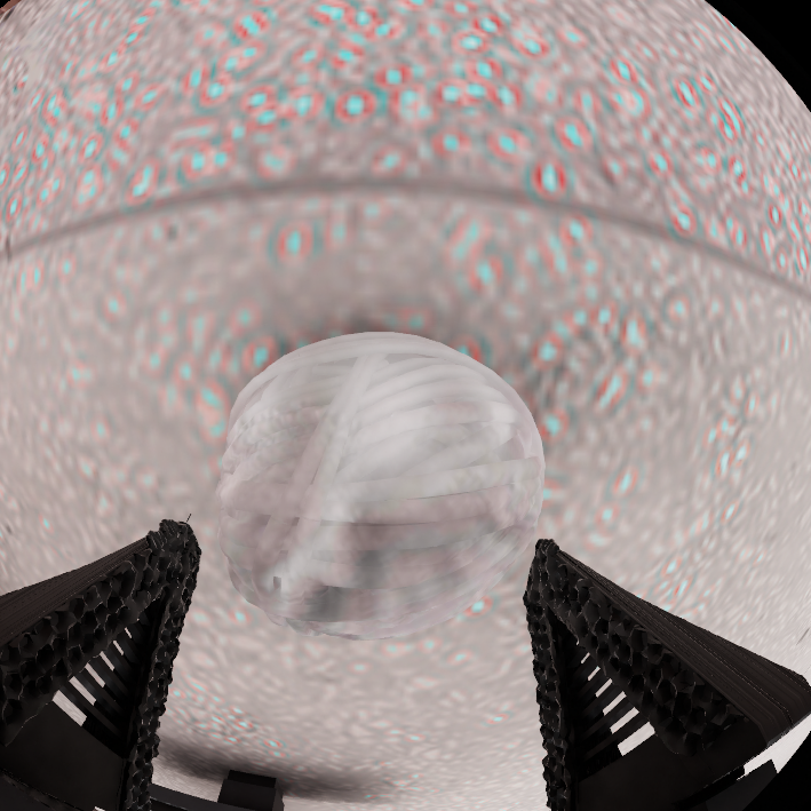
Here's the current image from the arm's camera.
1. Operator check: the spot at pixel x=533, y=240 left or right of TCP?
Right
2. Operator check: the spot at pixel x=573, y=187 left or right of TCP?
Right
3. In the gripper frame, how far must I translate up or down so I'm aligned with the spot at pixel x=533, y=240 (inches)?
Up 3 inches
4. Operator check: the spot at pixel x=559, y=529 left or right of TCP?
Right
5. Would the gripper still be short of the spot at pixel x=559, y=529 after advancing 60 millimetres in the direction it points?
Nope
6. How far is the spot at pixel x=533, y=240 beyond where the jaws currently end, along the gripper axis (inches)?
~2 inches
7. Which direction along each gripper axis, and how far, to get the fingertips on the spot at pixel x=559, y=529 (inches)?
Right 3 inches, down 1 inch, forward 1 inch
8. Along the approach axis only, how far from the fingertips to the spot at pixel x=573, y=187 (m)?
~0.06 metres
